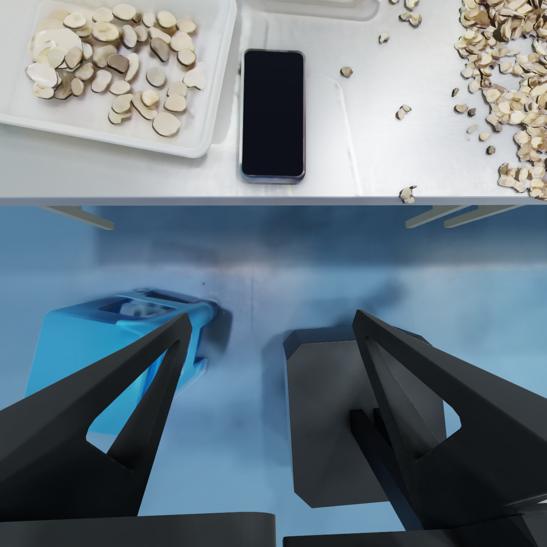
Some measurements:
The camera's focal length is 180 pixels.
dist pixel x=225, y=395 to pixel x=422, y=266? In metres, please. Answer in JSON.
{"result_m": 1.264}
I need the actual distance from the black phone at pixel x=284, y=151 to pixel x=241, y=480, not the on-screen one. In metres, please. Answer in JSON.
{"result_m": 1.388}
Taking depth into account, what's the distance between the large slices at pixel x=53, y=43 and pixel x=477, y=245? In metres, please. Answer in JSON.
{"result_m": 1.614}
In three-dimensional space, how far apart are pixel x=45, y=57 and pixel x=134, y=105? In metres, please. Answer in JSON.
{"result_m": 0.107}
